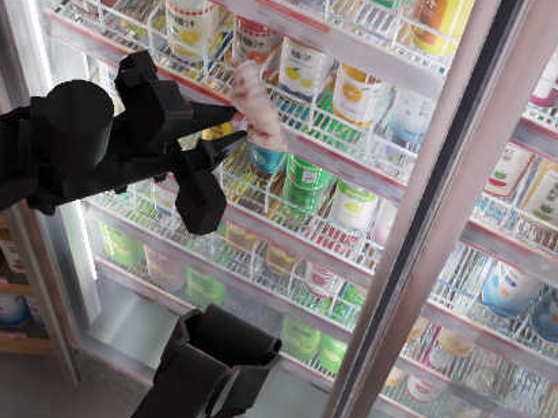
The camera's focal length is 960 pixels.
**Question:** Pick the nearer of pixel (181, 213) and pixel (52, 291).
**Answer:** pixel (181, 213)

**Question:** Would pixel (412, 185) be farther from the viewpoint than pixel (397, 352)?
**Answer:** No.

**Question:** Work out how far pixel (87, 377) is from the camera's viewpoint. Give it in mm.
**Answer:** 2393

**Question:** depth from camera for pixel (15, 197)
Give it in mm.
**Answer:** 849

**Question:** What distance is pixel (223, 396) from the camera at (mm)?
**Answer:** 699

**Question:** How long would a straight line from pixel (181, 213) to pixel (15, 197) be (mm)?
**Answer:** 153

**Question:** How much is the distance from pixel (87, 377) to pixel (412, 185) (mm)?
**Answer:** 1613

